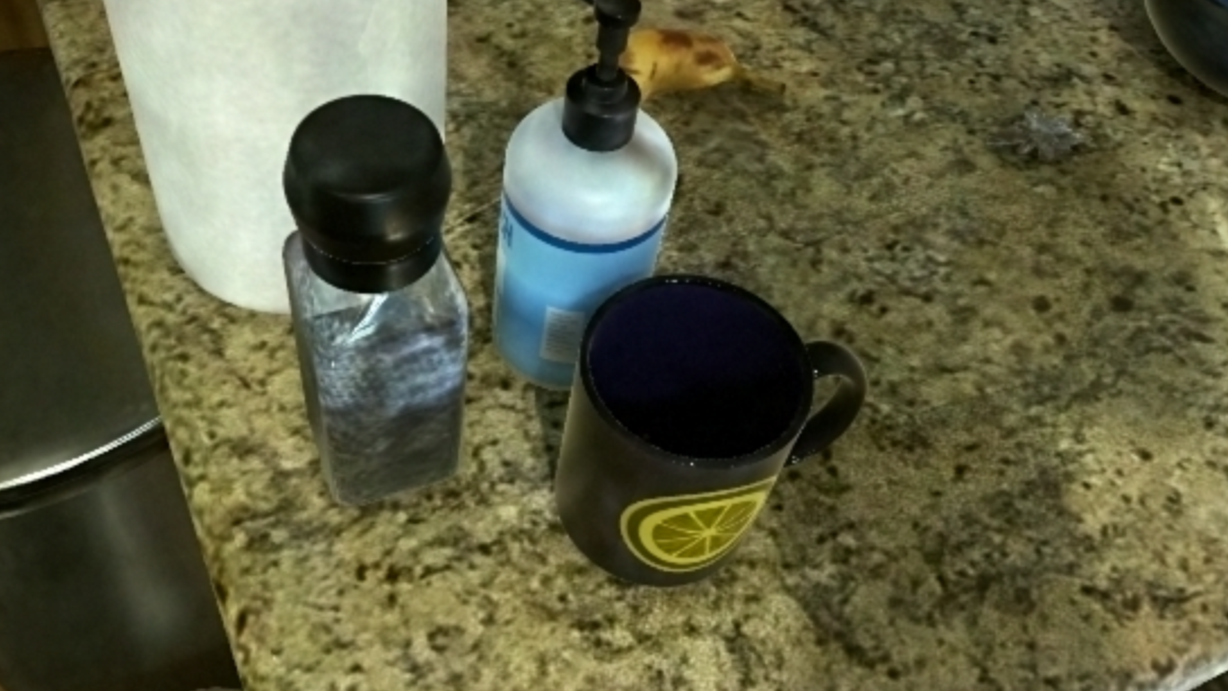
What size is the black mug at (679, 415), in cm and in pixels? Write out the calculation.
Physical size ≈ 12.0 cm
Opposite edges: (571, 537), (774, 309)
Apparent size = √((774 − 571)² + (537 − 309)²) = 305 px
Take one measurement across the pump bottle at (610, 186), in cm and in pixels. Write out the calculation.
Physical size ≈ 6.4 cm
Opposite edges: (503, 169), (672, 196)
Apparent size = √((672 − 503)² + (196 − 169)²) = 171 px
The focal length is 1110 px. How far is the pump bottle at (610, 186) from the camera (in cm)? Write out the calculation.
Depth = focal length × physical size ÷ apparent size = 1110 × 6.4 ÷ 171 = 41.5 cm
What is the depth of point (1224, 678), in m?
1.461
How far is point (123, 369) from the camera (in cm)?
85.4
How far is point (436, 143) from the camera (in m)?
0.337
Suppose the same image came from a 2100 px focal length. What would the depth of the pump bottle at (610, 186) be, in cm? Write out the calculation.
Depth = focal length × physical size ÷ apparent size = 2100 × 6.4 ÷ 171 = 78.6 cm
